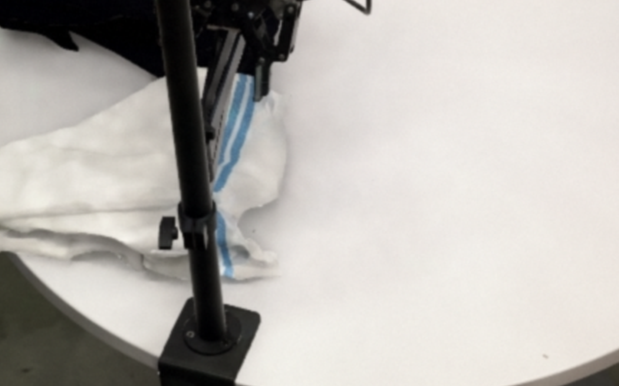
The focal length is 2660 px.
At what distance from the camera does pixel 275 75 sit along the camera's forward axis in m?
2.765

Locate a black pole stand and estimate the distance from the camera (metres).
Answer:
[214,347], 2.518 metres

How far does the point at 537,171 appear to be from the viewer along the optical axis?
2.662 meters

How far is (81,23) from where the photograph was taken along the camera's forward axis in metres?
2.762

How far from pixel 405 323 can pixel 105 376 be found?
93.4cm

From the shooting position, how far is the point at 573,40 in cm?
277.9

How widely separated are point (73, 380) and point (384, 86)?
0.828 m

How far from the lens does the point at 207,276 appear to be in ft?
8.039

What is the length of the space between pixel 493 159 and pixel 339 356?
0.290 meters

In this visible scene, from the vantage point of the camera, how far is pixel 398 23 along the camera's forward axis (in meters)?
2.807

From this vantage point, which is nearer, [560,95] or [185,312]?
[185,312]

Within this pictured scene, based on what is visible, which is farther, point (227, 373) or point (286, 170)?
point (286, 170)

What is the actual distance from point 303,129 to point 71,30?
0.283 metres

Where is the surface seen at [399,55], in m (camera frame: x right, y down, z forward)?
(0.094, -0.144, 2.776)

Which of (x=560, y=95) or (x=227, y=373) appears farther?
(x=560, y=95)

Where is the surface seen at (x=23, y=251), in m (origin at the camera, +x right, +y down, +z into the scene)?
(-0.280, 0.058, 2.616)

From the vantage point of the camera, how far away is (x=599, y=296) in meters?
2.553

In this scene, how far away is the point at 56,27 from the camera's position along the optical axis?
2.810 m
